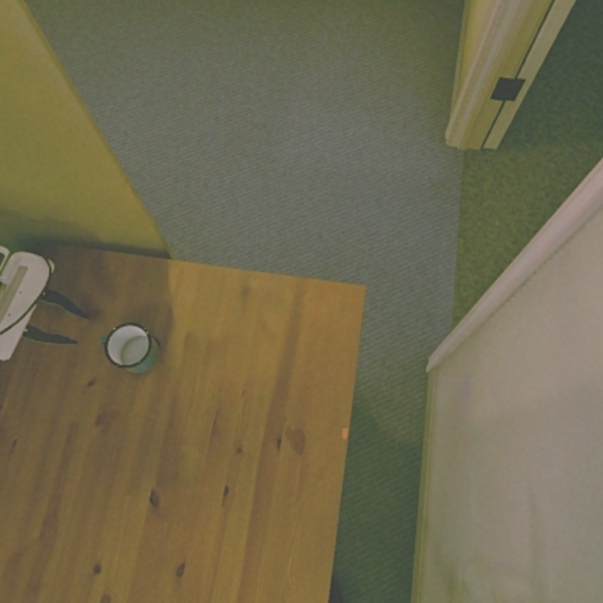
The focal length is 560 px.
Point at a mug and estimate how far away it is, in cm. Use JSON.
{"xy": [132, 352], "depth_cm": 117.1}
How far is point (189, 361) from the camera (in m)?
1.17
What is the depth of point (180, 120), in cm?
222.2
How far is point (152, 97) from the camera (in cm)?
225.5
